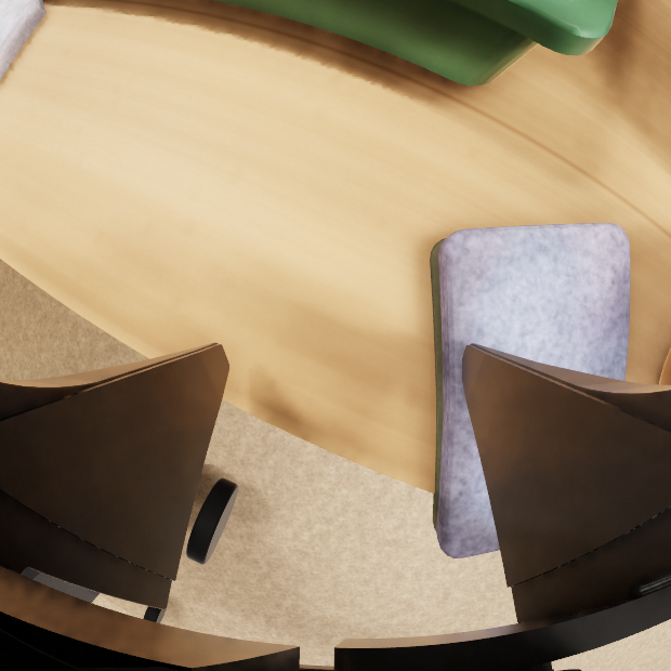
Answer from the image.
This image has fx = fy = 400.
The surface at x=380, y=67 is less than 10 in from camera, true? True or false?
true
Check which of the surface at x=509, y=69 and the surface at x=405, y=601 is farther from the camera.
the surface at x=405, y=601
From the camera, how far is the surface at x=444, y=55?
5 in
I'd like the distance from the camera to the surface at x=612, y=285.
5 in
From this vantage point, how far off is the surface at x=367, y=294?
5 in
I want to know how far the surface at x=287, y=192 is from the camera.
5 in
